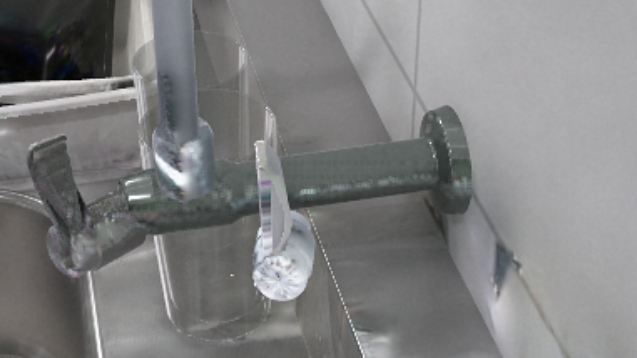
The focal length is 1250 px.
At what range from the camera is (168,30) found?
1.716 ft

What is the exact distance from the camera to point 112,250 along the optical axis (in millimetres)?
565

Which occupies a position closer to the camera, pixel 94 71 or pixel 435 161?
pixel 435 161

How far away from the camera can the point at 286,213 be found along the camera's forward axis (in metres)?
0.536

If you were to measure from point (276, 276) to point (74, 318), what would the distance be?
12.81 inches

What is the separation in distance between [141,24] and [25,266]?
185 mm

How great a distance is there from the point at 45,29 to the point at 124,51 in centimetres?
6.5

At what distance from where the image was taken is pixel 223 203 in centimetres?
58.0

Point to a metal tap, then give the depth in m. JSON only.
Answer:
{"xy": [161, 208], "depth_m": 0.574}

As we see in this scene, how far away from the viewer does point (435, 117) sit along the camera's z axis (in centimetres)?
60.4

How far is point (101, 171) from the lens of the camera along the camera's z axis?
84.3 centimetres

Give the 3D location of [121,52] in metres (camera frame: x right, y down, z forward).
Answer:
(-0.152, -0.097, 0.956)

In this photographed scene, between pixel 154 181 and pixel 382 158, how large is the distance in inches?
4.27

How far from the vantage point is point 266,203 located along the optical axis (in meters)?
0.529

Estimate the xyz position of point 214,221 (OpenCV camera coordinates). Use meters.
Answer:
(-0.048, 0.020, 0.585)

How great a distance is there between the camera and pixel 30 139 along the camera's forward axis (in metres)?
0.797
